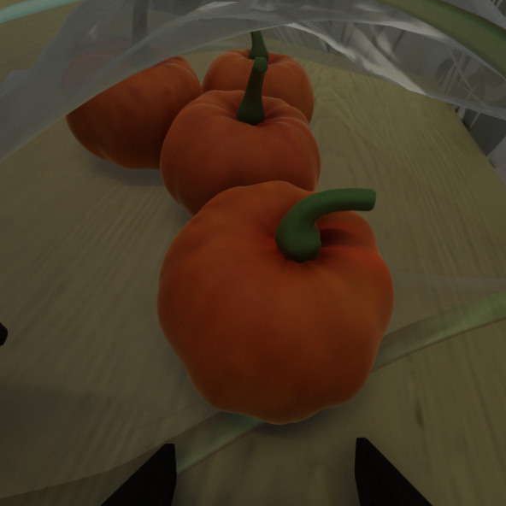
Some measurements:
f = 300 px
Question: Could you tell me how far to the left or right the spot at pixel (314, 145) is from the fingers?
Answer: Right 0.9 inches

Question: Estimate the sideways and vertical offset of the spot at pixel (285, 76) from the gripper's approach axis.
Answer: Right 0.4 inches; up 5.9 inches

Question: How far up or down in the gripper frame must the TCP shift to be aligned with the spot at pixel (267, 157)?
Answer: Up 3.8 inches

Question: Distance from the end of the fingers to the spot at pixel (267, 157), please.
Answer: Around 4.3 inches

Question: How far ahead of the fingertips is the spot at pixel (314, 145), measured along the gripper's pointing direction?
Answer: Around 2.8 inches

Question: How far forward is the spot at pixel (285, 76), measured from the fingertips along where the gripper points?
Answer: Around 4.7 inches

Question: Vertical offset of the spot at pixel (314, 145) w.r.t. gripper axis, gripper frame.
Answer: Up 4.1 inches

